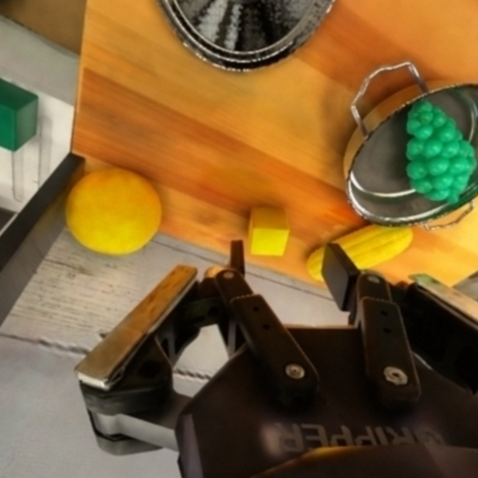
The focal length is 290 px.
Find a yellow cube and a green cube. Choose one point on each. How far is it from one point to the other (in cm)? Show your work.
Yellow cube: at (271, 242), depth ≈ 23.4 cm
Green cube: at (16, 120), depth ≈ 16.9 cm
Offset in the image plane ≈ 17.5 cm
Depth offset = 23.4 - 16.9 = 6.5 cm
Straight-line distance = sqrt(offset in the image plane^2 + depth offset^2) = sqrt(17.5^2 + 6.5^2) = 18.7 cm
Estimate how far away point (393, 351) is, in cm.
8.1
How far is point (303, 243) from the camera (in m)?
0.276
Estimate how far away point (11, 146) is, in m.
0.178
